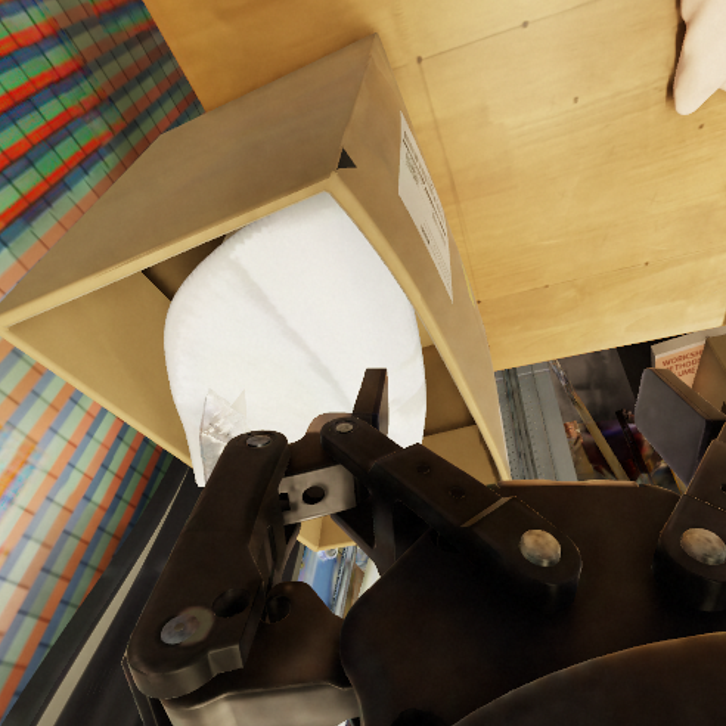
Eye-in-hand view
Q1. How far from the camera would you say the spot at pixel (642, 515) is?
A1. 3 inches.

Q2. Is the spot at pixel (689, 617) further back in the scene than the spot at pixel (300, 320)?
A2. No.

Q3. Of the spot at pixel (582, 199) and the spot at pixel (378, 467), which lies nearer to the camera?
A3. The spot at pixel (378, 467).

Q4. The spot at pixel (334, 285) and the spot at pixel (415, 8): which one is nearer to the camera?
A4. The spot at pixel (334, 285).

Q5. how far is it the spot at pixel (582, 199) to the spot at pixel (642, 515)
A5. 22 inches.

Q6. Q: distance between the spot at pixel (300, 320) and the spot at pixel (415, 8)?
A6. 13 inches.

